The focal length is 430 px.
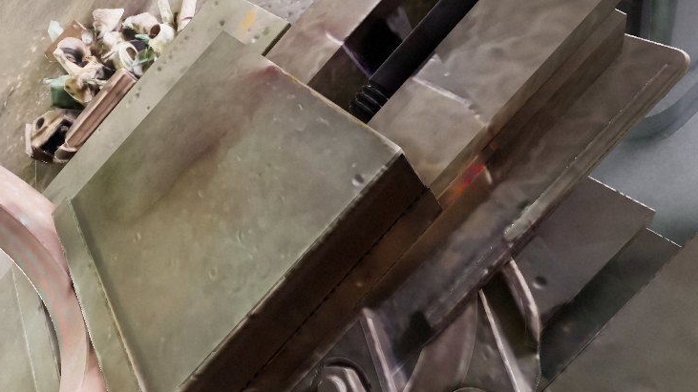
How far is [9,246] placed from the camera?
219 millimetres

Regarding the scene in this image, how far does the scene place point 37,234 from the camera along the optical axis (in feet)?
0.732

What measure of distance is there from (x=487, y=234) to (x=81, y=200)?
0.239 m

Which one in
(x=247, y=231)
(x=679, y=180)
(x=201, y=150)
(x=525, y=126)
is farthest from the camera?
(x=679, y=180)

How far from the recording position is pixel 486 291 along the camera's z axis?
296 mm

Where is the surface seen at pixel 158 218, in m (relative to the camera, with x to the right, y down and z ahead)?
(-0.101, 0.012, 0.211)

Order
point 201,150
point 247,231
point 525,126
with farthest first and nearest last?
point 525,126 → point 201,150 → point 247,231

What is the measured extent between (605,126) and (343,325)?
0.557 feet

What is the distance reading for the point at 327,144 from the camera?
0.627 ft

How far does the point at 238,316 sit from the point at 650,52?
25.3 centimetres

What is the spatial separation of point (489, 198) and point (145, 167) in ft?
0.644

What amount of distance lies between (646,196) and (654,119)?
11.9 centimetres

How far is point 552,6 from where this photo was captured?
22.4 centimetres

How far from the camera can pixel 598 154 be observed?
25.1 centimetres

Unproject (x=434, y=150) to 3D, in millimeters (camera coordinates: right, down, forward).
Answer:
(38, -23, 219)

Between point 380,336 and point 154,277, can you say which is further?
point 380,336

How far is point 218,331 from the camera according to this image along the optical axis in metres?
0.176

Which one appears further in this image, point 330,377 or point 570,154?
point 570,154

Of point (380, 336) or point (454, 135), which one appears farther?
point (380, 336)

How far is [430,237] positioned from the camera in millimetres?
247

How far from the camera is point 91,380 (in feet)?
0.601

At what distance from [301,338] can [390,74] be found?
0.159m

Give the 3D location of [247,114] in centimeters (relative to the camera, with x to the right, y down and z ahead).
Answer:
(-5.3, -4.3, 21.6)
